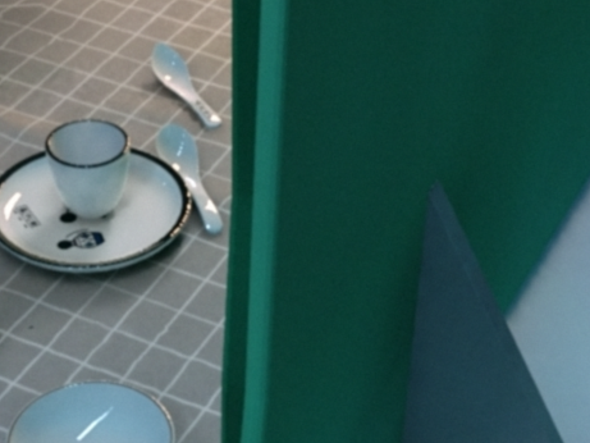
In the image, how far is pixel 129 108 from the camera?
1.565 metres

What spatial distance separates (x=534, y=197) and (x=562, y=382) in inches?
6.21

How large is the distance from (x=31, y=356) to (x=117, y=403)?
119 millimetres

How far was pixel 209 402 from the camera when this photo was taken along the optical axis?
123.4 centimetres

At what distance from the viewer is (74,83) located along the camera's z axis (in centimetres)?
159.9

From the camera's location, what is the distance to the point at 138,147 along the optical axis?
1.507 meters

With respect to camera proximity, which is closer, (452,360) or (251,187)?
(251,187)

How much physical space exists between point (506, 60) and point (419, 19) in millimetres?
213

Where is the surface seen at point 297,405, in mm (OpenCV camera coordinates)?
(1, 106, 868)

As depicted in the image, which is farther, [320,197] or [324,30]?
[320,197]

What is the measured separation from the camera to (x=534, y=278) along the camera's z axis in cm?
137.0

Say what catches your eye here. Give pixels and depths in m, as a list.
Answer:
- white cup (71, 155): 1.412 m
- plain white spoon (184, 149): 1.489 m
- plain white bowl (120, 425): 1.188 m

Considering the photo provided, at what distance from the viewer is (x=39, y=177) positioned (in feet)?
4.761

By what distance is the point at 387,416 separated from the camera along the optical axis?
1057mm

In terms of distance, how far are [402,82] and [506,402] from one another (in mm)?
286

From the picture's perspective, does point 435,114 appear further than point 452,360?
No

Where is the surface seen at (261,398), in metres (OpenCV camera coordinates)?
(-0.018, 0.096, 0.815)

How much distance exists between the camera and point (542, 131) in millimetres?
1218
